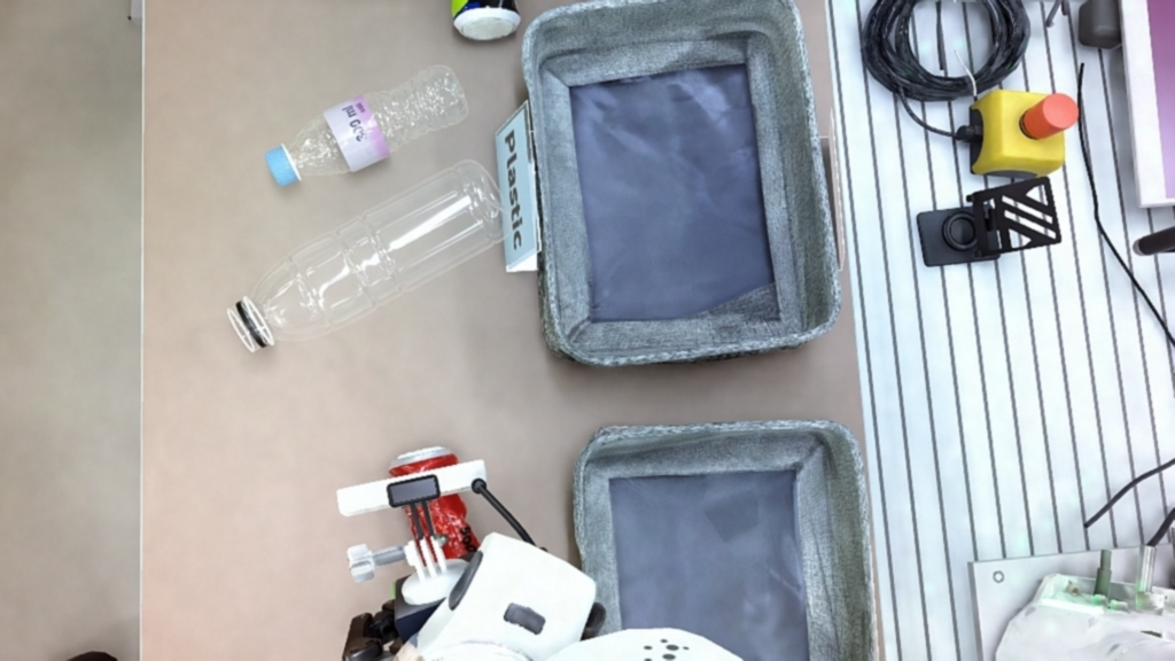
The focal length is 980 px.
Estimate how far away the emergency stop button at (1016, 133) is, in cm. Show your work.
Real size ~ 9.1 cm
Edges: (1013, 177), (1019, 90)
Size in the image = sqrt((1019 - 1013)**2 + (177 - 90)**2) = 87 px
Depth = focal length * real size / size in the image = 980 * 9.1 / 87 = 102.5 cm
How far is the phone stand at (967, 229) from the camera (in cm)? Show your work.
Real size ~ 14.2 cm
Edges: (920, 240), (1055, 209)
Size in the image = sqrt((1055 - 920)**2 + (240 - 209)**2) = 139 px
Depth = focal length * real size / size in the image = 980 * 14.2 / 139 = 100.1 cm
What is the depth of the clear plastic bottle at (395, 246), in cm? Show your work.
Real size ~ 23.1 cm
Edges: (236, 332), (500, 191)
Size in the image = sqrt((500 - 236)**2 + (332 - 191)**2) = 299 px
Depth = focal length * real size / size in the image = 980 * 23.1 / 299 = 75.7 cm
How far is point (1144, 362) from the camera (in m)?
1.036
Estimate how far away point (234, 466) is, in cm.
79.1
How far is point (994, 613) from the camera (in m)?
0.969
